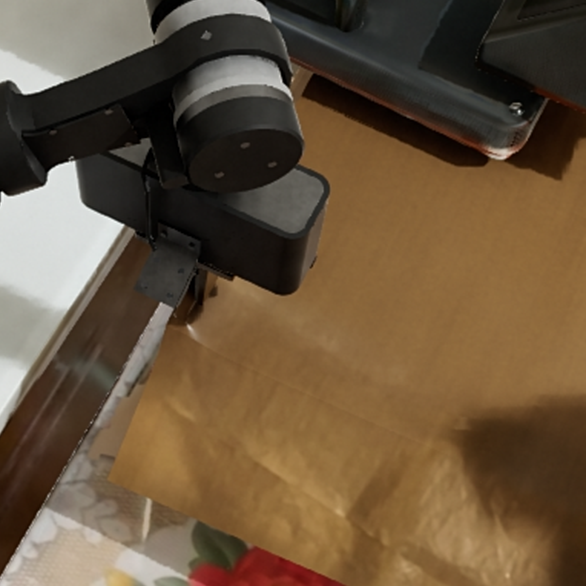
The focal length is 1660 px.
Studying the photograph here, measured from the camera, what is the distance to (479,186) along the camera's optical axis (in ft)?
3.680

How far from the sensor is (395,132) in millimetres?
1138

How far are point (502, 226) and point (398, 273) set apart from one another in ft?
0.267

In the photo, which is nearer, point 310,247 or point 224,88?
point 224,88

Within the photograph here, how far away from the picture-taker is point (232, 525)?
1.039 meters

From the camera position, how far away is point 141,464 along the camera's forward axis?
1.055 meters

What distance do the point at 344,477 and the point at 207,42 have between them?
37.1 centimetres

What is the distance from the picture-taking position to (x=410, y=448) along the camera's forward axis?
1.023 meters

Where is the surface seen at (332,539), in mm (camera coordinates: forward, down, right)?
(1028, 154, 24)

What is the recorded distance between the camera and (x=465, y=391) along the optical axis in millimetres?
1046

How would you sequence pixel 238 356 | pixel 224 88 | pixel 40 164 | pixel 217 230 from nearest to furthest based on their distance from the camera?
pixel 224 88, pixel 40 164, pixel 217 230, pixel 238 356

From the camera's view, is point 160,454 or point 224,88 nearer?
point 224,88

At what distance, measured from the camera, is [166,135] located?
0.764 meters

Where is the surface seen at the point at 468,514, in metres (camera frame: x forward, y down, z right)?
(1.010, 0.136, 0.108)

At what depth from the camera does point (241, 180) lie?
770mm

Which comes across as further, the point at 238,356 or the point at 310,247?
the point at 238,356

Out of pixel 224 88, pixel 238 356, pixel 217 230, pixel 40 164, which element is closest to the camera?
pixel 224 88

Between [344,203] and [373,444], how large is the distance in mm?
175

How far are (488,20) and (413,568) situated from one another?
36.4 cm

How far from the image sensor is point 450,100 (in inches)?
42.24

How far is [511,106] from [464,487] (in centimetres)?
24.9

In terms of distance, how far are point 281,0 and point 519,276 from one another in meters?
0.241

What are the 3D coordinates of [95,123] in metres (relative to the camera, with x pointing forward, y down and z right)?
(0.768, -0.078, -0.091)
